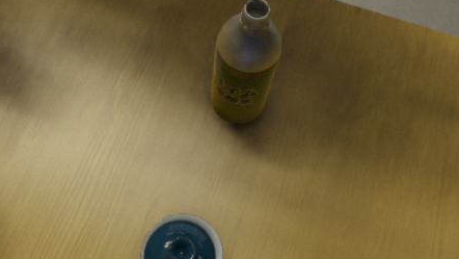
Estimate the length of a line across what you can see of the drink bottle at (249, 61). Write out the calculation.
Real size ≈ 6.3 cm
Endpoints: (215, 51), (275, 70)
Size in the image = sqrt((275 - 215)^2 + (70 - 51)^2) = 63 px
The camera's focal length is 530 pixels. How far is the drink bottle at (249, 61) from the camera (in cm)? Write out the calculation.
Distance = focal length * real size / size in the image = 530 * 6.3 / 63 = 53.0 cm
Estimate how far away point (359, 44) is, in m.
0.697
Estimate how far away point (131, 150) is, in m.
0.624
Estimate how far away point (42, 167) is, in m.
0.611
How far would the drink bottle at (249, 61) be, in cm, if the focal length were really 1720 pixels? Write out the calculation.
Distance = focal length * real size / size in the image = 1720 * 6.3 / 63 = 172.0 cm
